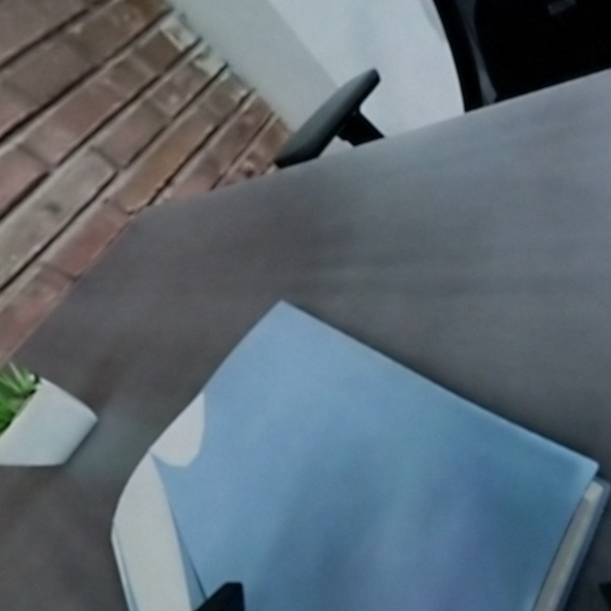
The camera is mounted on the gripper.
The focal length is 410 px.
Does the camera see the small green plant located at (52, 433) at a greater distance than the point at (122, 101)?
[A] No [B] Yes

A

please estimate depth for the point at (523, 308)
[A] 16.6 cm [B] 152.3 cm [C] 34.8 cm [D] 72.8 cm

A

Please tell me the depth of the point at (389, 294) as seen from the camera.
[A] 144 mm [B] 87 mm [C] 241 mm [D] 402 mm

C

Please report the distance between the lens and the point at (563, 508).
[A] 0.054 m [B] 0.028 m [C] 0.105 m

C

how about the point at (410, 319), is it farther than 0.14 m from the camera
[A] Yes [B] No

A

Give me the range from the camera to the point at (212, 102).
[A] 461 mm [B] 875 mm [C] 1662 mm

B

